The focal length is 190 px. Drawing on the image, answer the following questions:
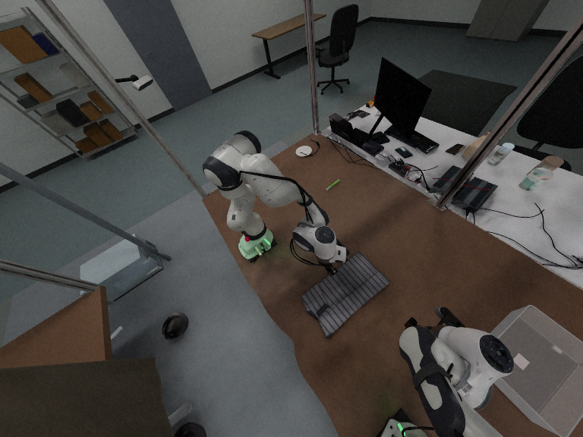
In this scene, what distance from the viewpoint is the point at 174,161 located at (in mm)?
1207

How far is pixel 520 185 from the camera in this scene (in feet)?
3.714

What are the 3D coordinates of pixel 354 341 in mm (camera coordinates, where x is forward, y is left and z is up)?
(849, -282, -553)

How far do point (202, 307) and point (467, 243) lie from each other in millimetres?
2046

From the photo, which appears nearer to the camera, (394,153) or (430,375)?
(430,375)

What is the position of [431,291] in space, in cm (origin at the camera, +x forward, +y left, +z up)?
(90.8, -67.6, -35.3)

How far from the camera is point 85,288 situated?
115.7 cm

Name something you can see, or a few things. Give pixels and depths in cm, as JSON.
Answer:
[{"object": "pale green container", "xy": [534, 181], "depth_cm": 106.3}, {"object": "screen", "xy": [395, 86], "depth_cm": 128.3}, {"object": "brown cylindrical container", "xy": [547, 164], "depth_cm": 106.4}, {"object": "dark upright box", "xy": [341, 129], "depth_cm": 157.6}, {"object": "keyboard", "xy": [418, 138], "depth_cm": 144.8}]

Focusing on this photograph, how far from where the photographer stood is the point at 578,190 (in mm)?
1072

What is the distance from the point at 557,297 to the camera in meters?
0.822

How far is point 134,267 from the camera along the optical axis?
5.951ft

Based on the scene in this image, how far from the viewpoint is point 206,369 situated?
148.6 centimetres

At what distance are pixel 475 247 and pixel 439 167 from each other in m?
0.613

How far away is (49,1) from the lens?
25.55 inches

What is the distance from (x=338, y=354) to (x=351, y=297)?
0.250 metres

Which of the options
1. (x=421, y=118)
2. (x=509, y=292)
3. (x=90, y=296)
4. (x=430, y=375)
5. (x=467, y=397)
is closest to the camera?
(x=430, y=375)

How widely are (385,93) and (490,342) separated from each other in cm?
158.0

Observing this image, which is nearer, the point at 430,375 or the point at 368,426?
the point at 430,375
